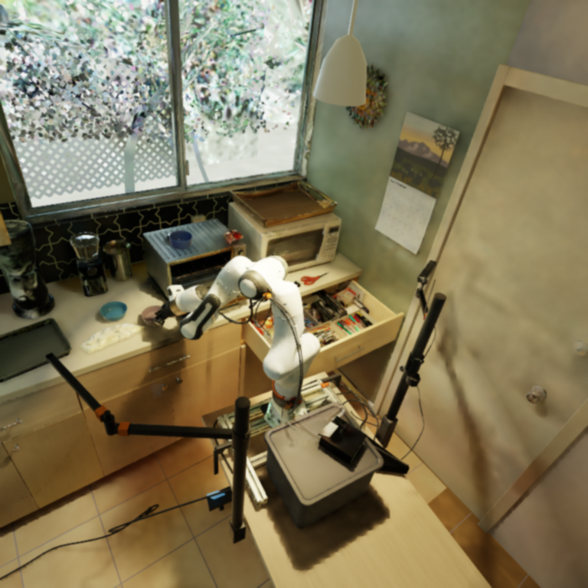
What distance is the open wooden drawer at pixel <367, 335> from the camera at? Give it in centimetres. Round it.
It's 216 centimetres away.
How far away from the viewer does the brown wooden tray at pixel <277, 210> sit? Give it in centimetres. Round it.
Around 230 centimetres.
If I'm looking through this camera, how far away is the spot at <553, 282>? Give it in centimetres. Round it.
Depth: 161 centimetres.
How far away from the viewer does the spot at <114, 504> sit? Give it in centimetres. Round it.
I'd estimate 214 centimetres.
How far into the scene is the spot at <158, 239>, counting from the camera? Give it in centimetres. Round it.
Close to 202 centimetres.
